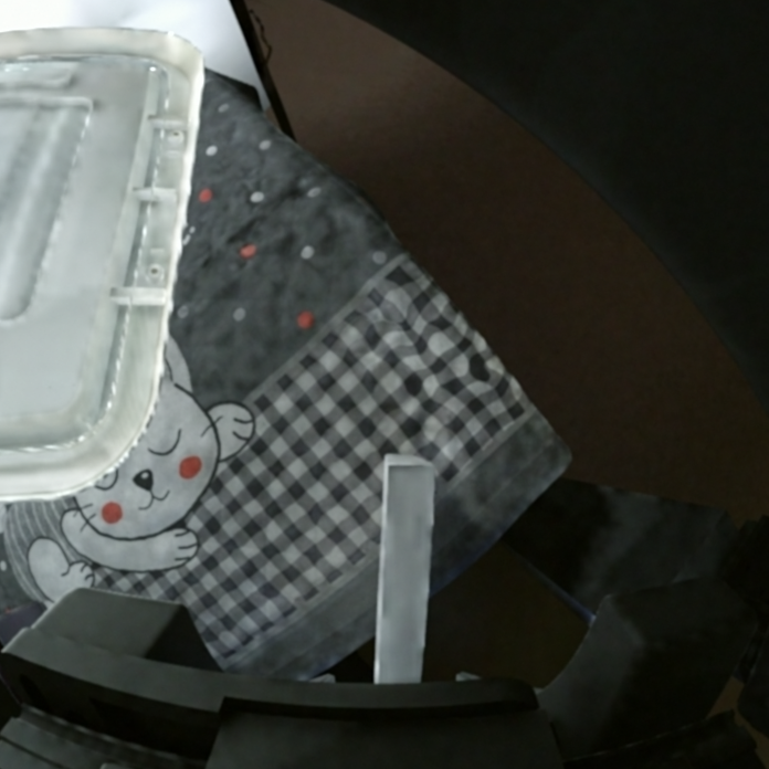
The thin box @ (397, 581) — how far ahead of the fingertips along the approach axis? Around 4.9cm forward.
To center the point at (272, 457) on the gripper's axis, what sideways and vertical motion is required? Move 8.0cm left and 2.7cm up.
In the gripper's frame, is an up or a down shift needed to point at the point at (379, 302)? Move up.
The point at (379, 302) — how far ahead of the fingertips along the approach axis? Around 18.5cm forward.
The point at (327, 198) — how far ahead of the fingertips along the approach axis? Around 20.5cm forward.
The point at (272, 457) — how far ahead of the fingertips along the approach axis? Around 15.8cm forward.
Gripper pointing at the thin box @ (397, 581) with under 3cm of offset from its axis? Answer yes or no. Yes
